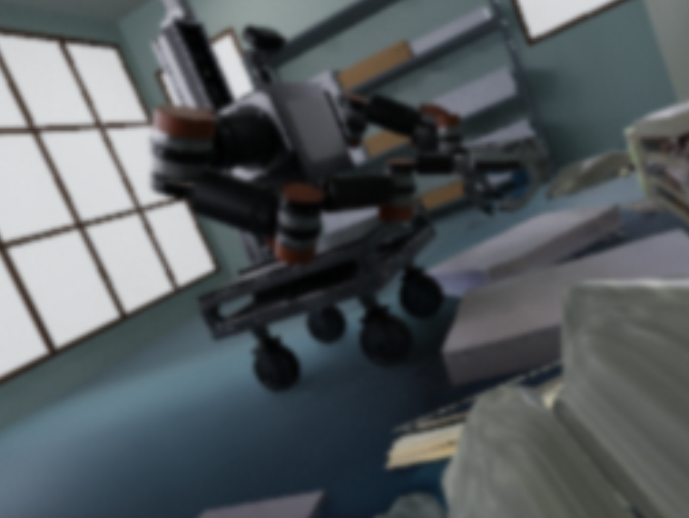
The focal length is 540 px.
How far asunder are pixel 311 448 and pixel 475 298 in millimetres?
570

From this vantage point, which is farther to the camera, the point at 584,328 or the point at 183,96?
the point at 183,96

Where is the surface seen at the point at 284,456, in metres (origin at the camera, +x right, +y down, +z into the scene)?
(-0.122, 0.432, 1.191)

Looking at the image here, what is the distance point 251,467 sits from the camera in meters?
1.209

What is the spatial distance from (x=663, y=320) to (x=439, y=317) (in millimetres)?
1135

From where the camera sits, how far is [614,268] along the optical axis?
1186 mm

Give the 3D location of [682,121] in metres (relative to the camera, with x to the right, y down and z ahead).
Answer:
(0.859, -0.346, 1.302)

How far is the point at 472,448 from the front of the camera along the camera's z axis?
25.03 inches

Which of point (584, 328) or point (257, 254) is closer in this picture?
point (584, 328)

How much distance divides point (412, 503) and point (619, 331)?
35.5 cm

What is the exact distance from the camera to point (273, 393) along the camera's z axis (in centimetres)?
164.3

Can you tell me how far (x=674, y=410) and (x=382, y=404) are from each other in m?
0.799

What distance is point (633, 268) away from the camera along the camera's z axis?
1.142 metres

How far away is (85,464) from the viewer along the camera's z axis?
1757 mm

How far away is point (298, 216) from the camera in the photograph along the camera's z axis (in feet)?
3.500

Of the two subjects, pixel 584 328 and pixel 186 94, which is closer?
pixel 584 328

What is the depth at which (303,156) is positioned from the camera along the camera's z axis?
1.412 metres

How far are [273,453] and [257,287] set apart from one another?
1.398 feet

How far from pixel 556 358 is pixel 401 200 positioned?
0.461m

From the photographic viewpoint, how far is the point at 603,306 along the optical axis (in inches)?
24.09

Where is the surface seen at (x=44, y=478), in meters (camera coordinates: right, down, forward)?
(-0.958, 0.710, 1.802)
